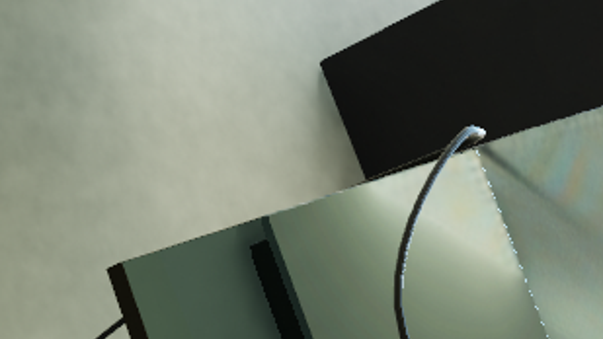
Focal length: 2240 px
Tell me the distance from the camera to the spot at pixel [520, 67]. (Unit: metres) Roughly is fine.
2.5 m.

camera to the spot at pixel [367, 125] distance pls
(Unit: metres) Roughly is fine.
2.7 m.

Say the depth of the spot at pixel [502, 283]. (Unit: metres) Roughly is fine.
1.8 m.

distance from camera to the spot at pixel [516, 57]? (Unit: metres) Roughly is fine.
2.5 m.

